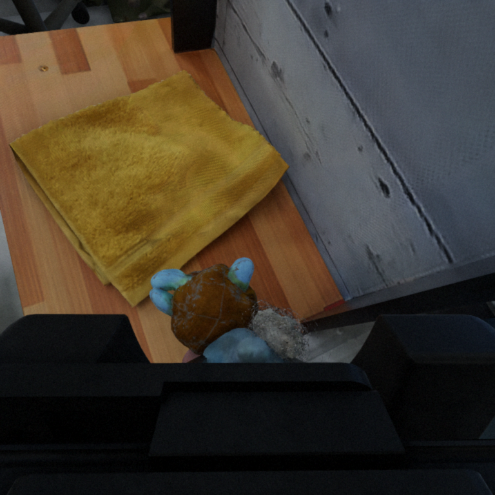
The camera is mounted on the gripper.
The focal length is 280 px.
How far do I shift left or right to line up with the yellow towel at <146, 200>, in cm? left: 7.9cm
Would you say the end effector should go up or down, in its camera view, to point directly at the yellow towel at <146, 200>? up
